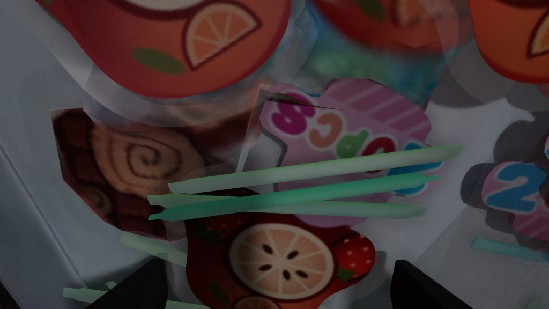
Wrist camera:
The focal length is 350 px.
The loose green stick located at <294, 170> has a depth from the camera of four inches.
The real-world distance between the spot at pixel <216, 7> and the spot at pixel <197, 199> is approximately two inches.
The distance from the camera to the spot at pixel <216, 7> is three inches.
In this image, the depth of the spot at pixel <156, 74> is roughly three inches.
